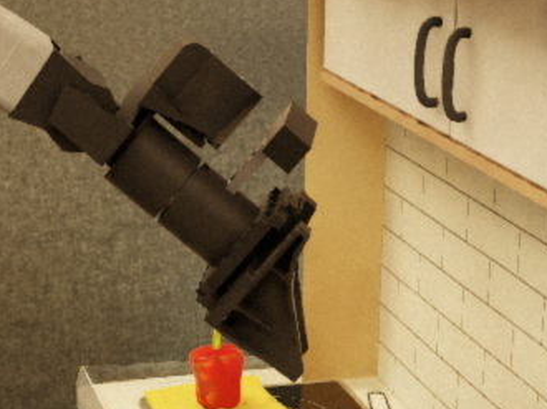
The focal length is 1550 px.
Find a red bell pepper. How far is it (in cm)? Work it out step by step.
Position in the image: (211, 378)
Edges: (192, 370), (243, 370)
Size in pixels = 243 - 192 = 51 px
Real size ≈ 4.4 cm
Distance = focal length · real size / size in pixels = 1550 · 4.4 / 51 = 133.7 cm
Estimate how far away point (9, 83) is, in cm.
105.7
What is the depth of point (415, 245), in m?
1.353
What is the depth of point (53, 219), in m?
1.524
